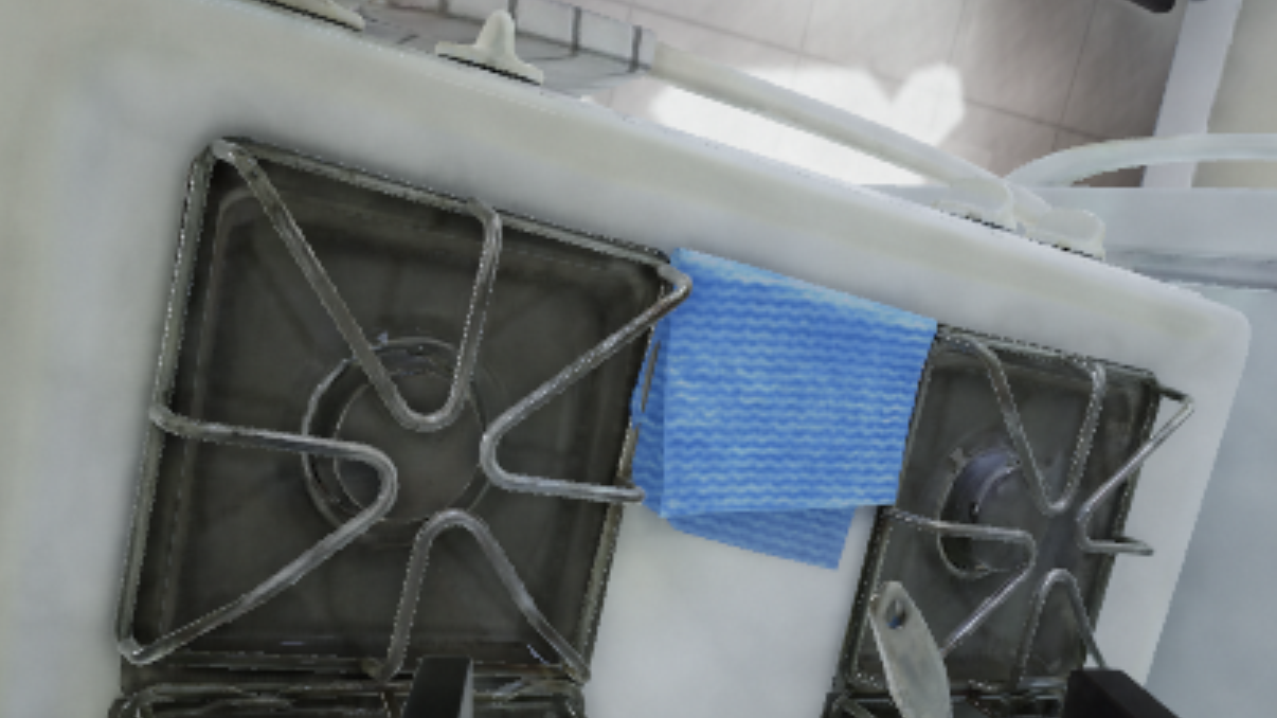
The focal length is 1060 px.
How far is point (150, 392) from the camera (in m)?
0.41
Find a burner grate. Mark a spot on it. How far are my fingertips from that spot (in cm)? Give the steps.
Where the fingertips would meet: pixel (746, 685), depth ≈ 16.8 cm
Burner grate: pixel (459, 392), depth ≈ 42.8 cm
Ahead = object depth − fingertip depth = 42.8 − 16.8 = 26.0 cm
Right of the fingertips ≈ -6.9 cm
Down from the fingertips ≈ -6.6 cm
Straight-line distance = √(ahead² + right² + down²) = √(26.0² + (-6.9)² + (-6.6)²) = 27.7 cm
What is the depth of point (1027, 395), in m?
0.67
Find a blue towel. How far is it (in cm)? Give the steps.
Position in the image: (779, 440)
Edges: (736, 546), (808, 283)
Apparent span = √((808 − 736)² + (546 − 283)²) = 273 px
True span ≈ 14.0 cm
Depth = focal length × true span ÷ apparent span = 1060 × 14.0 ÷ 273 = 54.4 cm
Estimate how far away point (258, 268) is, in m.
0.43
